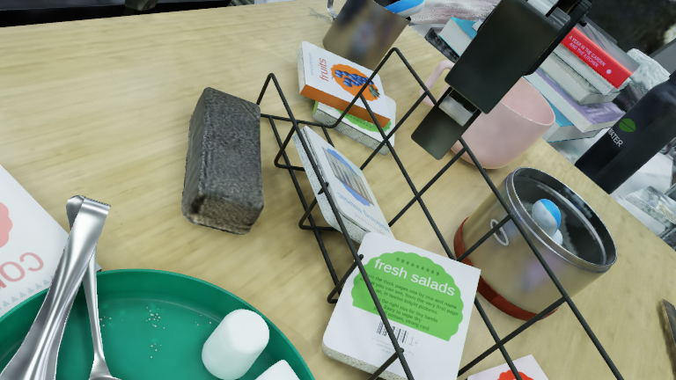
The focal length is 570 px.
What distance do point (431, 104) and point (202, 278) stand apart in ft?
1.253

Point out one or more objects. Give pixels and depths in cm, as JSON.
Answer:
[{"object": "silver utensil", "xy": [35, 365], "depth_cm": 26.4}, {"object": "stacked book", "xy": [565, 54], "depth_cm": 98.8}, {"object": "black wire basket", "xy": [384, 318], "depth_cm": 34.3}, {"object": "dark grey block", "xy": [221, 184], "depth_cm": 38.9}]

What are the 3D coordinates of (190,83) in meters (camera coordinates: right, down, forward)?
(-0.131, -0.095, 0.504)

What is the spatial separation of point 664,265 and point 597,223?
0.304 meters

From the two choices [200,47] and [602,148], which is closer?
[200,47]

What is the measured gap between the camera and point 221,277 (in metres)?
0.373

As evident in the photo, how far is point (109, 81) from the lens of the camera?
45.1 centimetres

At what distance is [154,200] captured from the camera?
0.389 m

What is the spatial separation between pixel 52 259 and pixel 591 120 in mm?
844

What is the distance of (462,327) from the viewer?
0.379 m

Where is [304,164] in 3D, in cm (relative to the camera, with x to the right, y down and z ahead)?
(-2.5, -1.9, 43.6)

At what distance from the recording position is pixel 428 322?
37.9 centimetres

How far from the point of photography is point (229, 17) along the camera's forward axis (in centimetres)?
62.4

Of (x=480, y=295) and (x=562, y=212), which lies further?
(x=562, y=212)

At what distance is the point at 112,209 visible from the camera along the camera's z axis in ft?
1.202

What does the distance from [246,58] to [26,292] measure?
0.355 meters

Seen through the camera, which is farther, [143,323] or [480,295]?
[480,295]

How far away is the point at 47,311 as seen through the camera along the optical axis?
0.275 meters
